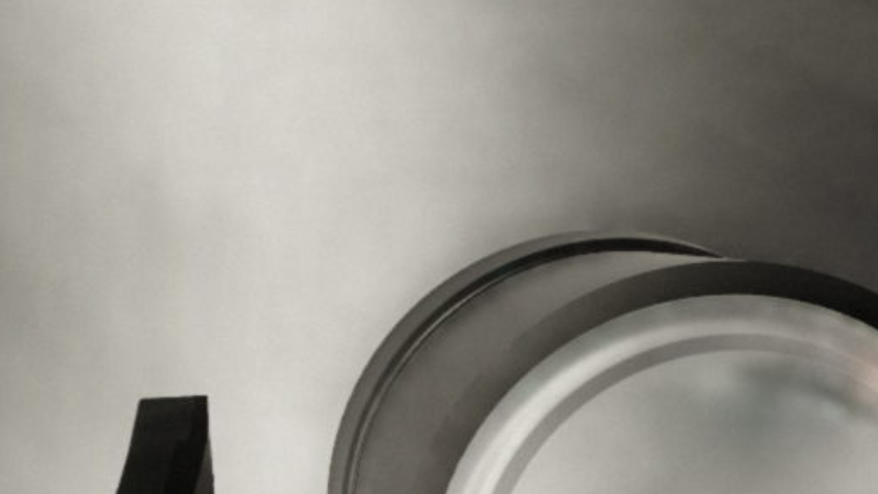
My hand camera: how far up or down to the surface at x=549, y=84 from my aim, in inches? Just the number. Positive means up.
+1.0
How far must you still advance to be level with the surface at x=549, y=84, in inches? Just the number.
2.1
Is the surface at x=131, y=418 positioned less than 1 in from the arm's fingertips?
No
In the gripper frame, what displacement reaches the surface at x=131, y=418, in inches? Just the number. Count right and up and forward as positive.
(-2.3, -0.6, +1.5)
